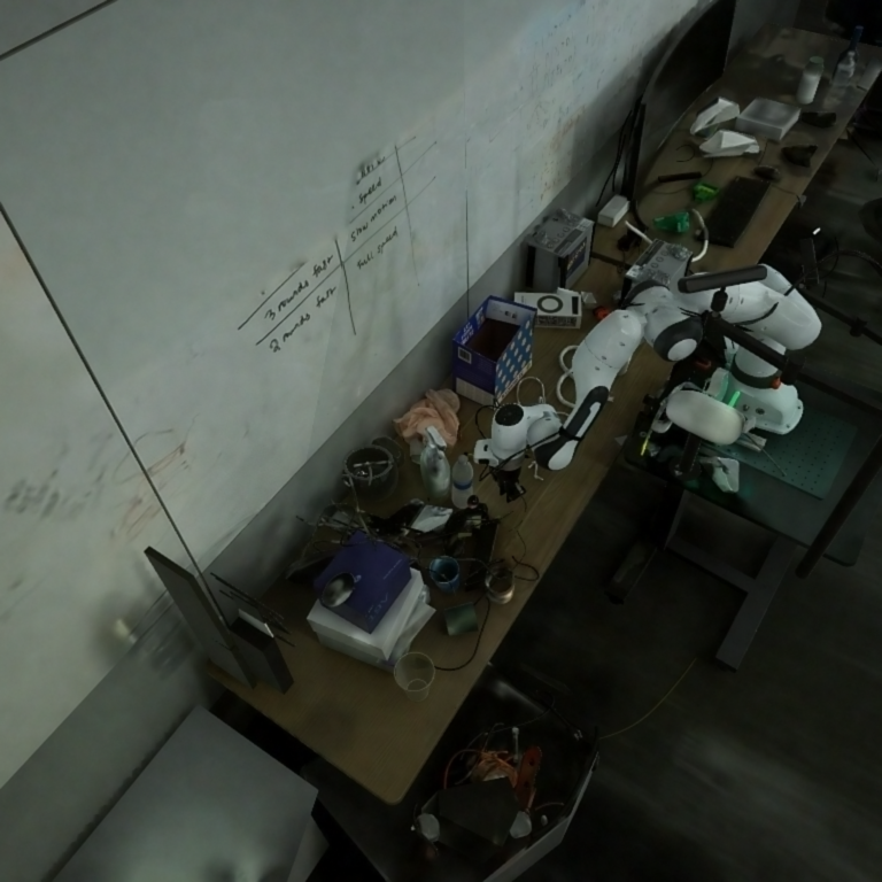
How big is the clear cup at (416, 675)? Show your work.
Real size: about 10.2 cm
Edge pixels: (399, 658), (429, 688)
Apparent size = sqrt((429 - 399)^2 + (688 - 658)^2) = 42 px
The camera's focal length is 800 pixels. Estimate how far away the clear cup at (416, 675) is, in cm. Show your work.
Depth = focal length * real size / apparent size = 800 * 10.2 / 42 = 194.3 cm
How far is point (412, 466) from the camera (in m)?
2.42
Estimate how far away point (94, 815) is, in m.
2.01
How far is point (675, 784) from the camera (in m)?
2.40
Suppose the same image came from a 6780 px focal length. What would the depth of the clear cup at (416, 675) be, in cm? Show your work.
Depth = focal length * real size / apparent size = 6780 * 10.2 / 42 = 1646.6 cm
